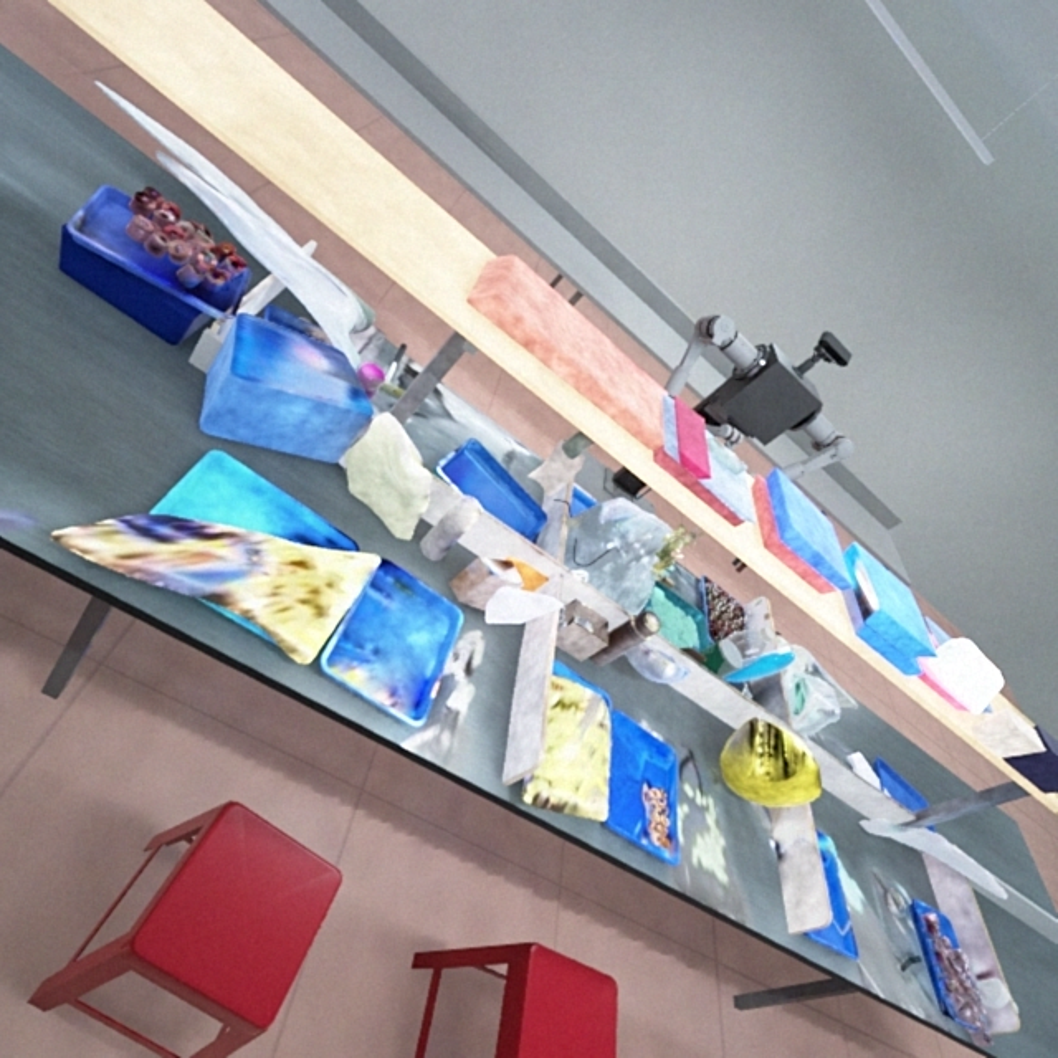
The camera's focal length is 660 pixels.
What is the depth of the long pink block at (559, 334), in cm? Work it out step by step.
Real size ≈ 48.5 cm
Endpoints: (481, 271), (662, 418)
Size in pixels = √((662 − 481)² + (418 − 271)²) = 233 px
Distance from the camera = focal length × real size / size in pixels = 660 × 48.5 / 233 = 137.4 cm
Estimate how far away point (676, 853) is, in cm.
160.3
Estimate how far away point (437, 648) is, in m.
1.500
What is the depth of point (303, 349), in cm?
148.2
